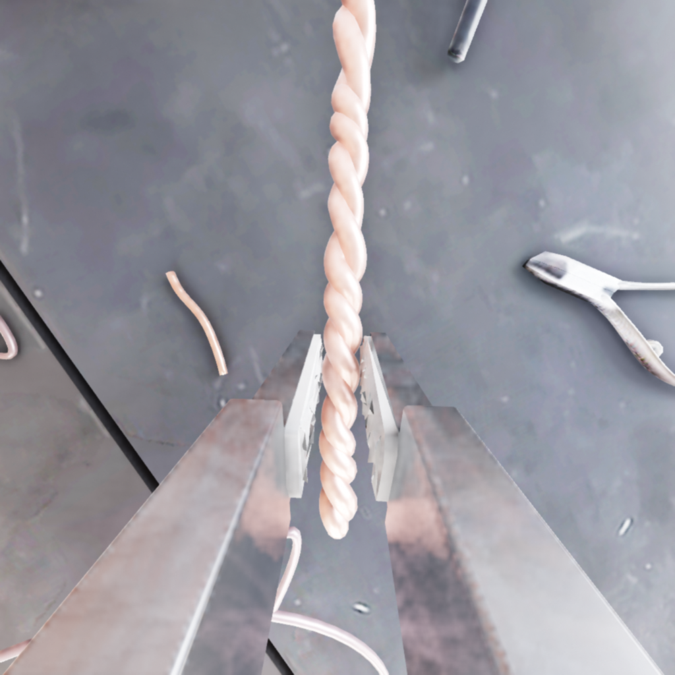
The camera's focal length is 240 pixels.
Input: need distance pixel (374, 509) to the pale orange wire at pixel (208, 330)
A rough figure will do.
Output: 5 inches
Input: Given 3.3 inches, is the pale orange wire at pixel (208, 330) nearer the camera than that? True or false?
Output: False
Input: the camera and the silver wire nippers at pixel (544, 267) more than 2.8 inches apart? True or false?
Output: True
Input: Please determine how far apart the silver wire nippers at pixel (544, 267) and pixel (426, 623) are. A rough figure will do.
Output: 5 inches
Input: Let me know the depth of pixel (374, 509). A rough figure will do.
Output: 5 inches
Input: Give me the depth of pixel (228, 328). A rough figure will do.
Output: 5 inches
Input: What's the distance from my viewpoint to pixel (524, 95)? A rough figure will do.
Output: 4 inches
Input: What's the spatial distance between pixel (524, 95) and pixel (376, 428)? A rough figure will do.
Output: 6 inches
